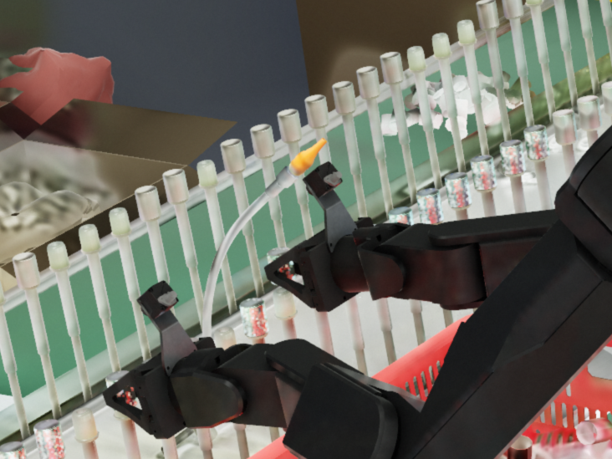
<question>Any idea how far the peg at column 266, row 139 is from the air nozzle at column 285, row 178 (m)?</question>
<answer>Approx. 0.41 m</answer>
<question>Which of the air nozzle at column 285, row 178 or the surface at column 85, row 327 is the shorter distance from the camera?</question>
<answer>The air nozzle at column 285, row 178</answer>
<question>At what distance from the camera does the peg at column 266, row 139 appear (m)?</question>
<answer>Approx. 3.76 m</answer>
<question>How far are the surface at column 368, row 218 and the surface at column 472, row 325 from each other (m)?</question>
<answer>Approx. 0.62 m</answer>
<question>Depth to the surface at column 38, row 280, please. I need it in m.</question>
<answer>Approx. 3.49 m</answer>
